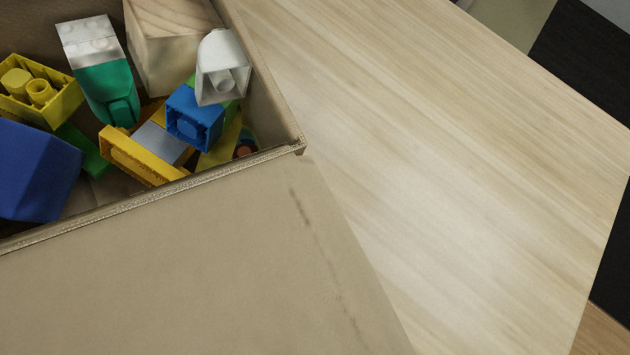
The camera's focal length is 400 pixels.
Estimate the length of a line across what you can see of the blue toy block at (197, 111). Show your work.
Real span ≈ 4.4 cm
Edges: (171, 95), (225, 129)
Span in pixels = √((225 - 171)² + (129 - 95)²) = 64 px
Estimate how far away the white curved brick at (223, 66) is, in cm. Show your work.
Real span ≈ 4.5 cm
Edges: (223, 27), (223, 101)
Span in pixels = 101 - 27 = 74 px
Distance from the camera = focal length · real span / span in pixels = 400 · 4.5 / 74 = 24.3 cm
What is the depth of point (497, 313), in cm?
31.3
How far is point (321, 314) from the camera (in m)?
0.18
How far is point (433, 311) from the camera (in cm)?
30.2
